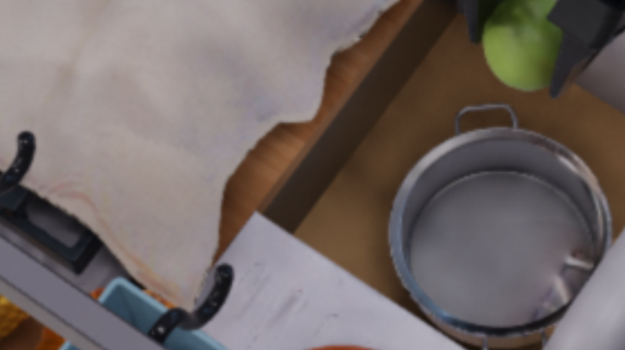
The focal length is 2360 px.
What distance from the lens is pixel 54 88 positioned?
2.998 ft

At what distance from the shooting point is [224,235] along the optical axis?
0.931m

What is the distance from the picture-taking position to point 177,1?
918 mm

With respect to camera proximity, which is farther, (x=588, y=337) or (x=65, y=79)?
(x=65, y=79)

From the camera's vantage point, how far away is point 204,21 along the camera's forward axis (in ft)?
3.007

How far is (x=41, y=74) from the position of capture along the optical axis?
91.9 centimetres

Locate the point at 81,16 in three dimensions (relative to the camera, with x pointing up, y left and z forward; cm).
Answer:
(6.2, 9.1, 92.6)

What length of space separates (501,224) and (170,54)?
0.646 ft

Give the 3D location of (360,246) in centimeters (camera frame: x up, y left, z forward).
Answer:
(-3.1, -2.1, 103.2)

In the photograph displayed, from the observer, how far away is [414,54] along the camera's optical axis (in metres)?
1.043

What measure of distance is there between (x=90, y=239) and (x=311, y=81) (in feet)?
0.357

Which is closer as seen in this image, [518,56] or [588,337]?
[588,337]

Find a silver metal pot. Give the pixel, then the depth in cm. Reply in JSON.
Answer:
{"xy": [527, 215], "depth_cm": 102.9}

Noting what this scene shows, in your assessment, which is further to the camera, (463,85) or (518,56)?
(463,85)

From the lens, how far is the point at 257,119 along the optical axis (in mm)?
923

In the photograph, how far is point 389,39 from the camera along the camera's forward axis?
3.157 feet

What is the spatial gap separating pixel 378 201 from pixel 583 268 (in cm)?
9.5

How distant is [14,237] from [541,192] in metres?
0.243
